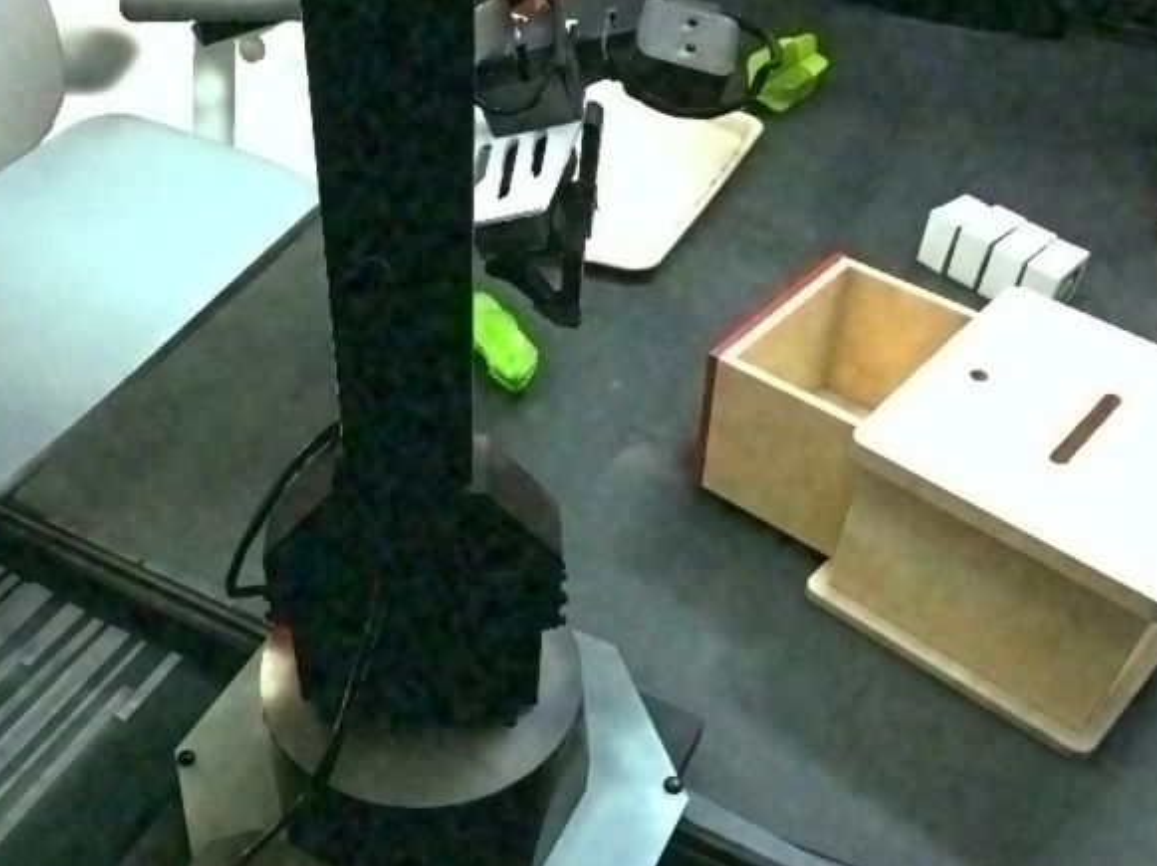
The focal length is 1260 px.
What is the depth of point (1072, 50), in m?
0.995
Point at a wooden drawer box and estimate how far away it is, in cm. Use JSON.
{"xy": [881, 421], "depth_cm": 56.7}
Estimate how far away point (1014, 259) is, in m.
0.766
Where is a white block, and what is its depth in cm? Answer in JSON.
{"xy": [982, 231], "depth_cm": 77.8}
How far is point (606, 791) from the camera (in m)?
0.527
